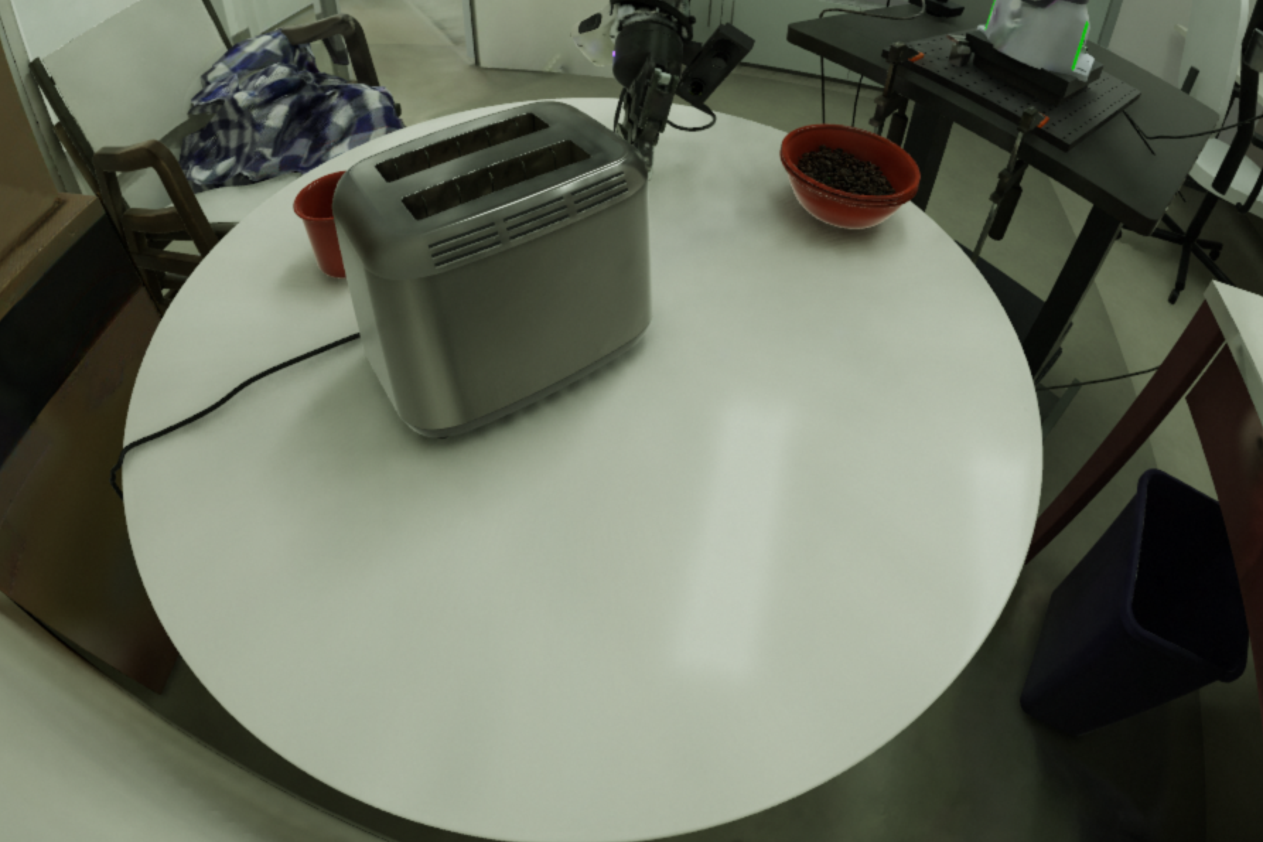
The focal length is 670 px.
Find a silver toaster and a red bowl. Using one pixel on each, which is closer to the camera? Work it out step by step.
Silver toaster: pixel (488, 265), depth ≈ 42.1 cm
Red bowl: pixel (860, 142), depth ≈ 77.1 cm
Depths: 42.1 < 77.1
Closer to the camera: silver toaster
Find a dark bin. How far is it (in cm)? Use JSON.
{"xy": [1150, 572], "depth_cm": 95.9}
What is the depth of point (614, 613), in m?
0.419
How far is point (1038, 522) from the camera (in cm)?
113.1
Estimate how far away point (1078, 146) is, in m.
0.710
